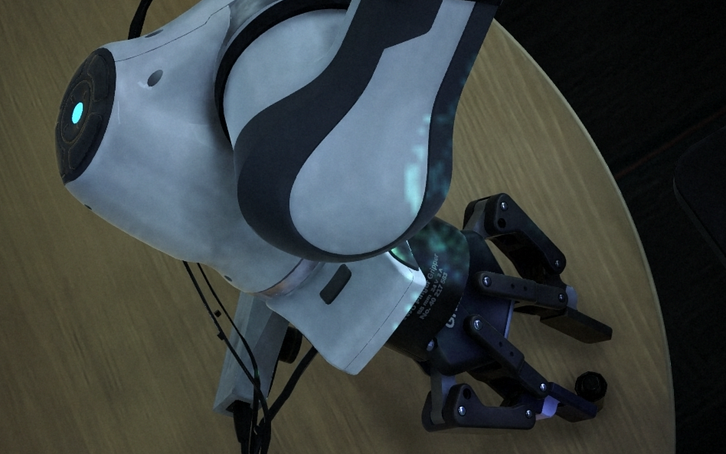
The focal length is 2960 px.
Input: what is distance of pixel <258, 89> to the camera
Measure in meters. Number only.
Output: 1.39
Input: what is distance of pixel <485, 23> to the camera
Measure in meters. Number only.
Output: 1.35
Input: what is distance of pixel <397, 347> to the camera
Measure in meters. Number only.
Output: 1.57
